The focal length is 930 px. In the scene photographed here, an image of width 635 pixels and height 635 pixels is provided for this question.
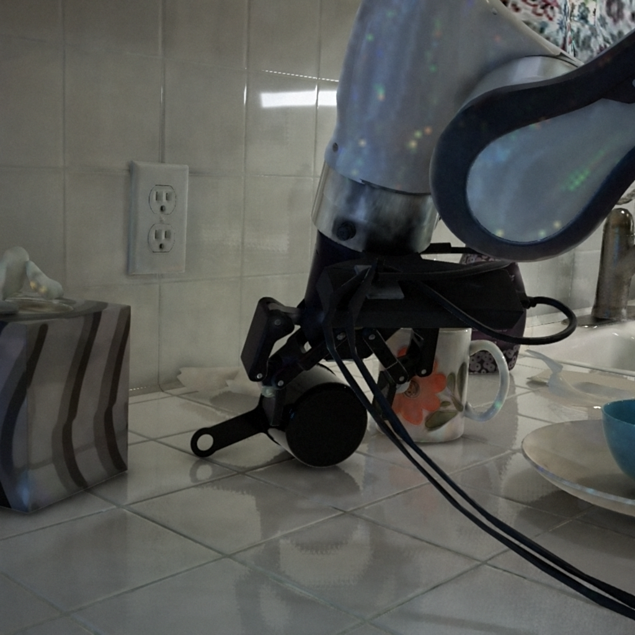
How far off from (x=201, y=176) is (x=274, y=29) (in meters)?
0.191

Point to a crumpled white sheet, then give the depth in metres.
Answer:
(212, 384), 0.939 metres

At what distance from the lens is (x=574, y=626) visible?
1.625 feet

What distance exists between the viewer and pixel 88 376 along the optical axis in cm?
65.9

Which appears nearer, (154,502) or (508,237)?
(508,237)

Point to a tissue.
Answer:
[49,289]

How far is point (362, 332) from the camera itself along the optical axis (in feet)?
2.279

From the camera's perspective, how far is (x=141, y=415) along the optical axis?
2.856 feet

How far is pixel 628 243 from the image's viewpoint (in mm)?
1539

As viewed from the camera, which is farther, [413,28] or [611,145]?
[413,28]

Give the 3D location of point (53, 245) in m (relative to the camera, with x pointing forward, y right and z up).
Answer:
(0.860, -0.245, 0.067)

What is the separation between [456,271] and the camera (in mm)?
594

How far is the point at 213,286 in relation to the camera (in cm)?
101.0

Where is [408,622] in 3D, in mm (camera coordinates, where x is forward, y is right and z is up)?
(492, 49, -162)

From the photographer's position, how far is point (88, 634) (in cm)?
46.5

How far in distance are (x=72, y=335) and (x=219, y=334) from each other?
0.392 meters

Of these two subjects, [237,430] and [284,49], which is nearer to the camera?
[237,430]

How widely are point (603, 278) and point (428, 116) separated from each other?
3.515 ft

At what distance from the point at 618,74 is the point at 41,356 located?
394mm
